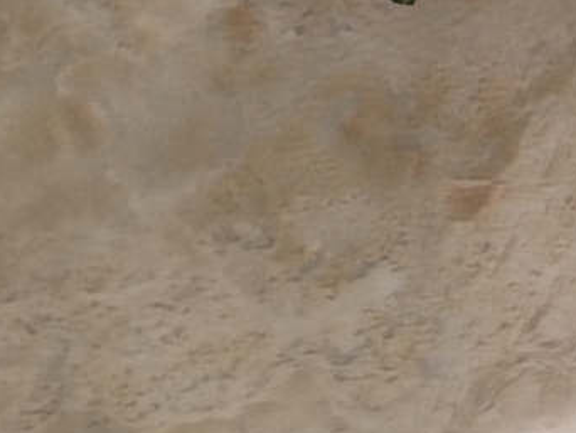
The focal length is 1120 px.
camera range to point column 339, row 46 - 0.188 metres.
point column 80, row 174 to point column 170, row 390 straight line - 0.044 metres.
Euclidean point column 504, row 294–point column 339, row 46 - 0.053 metres.
3D distance between point column 558, row 331 and point column 501, row 101 - 0.044 metres.
camera-to-point column 504, row 294 distance - 0.201 metres.
point column 415, row 61 depth (from camera) - 0.189 metres.
